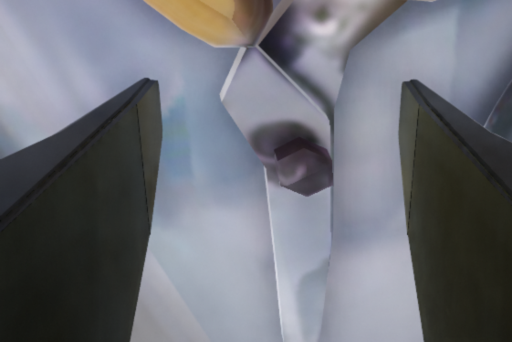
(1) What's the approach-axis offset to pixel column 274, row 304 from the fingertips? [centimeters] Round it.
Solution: about 2 centimeters
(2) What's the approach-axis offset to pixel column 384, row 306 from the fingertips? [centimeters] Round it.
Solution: about 2 centimeters
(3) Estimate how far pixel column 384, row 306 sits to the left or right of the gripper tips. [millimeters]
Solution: right: 27 millimeters
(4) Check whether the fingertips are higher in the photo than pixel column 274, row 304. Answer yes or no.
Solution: yes
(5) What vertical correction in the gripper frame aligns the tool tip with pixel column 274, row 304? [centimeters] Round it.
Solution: down: 6 centimeters
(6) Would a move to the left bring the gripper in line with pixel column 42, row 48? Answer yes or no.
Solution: yes
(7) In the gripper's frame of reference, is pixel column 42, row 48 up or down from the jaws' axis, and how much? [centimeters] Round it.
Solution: up: 2 centimeters
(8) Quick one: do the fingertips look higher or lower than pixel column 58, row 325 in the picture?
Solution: higher
